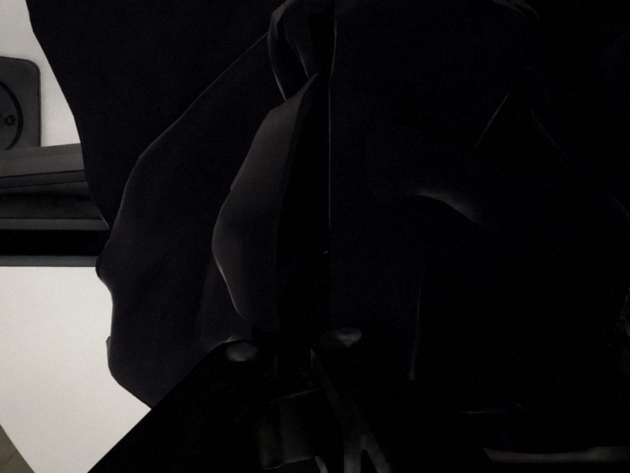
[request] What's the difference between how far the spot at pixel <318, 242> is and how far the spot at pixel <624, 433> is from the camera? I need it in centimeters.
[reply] 6.4cm behind.
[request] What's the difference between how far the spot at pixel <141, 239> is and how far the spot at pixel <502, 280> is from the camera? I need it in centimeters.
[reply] 8.5cm behind.
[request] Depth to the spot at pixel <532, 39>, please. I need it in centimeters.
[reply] About 10.2cm.
